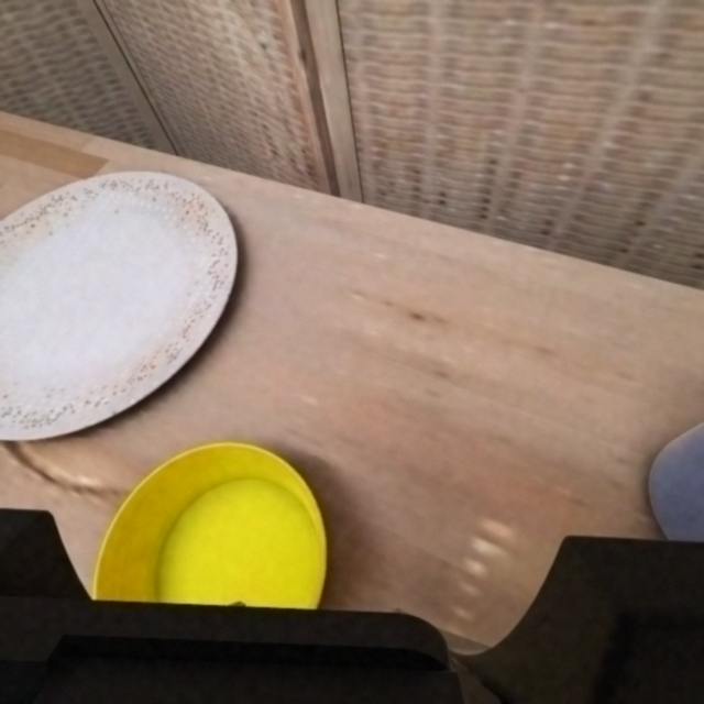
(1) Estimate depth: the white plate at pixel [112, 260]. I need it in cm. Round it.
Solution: 37
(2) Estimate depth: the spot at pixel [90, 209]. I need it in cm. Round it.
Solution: 40
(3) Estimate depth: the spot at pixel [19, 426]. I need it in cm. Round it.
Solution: 29
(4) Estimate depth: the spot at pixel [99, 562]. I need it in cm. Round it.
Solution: 22
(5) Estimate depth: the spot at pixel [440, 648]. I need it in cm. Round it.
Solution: 3
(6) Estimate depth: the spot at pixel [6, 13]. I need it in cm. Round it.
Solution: 54
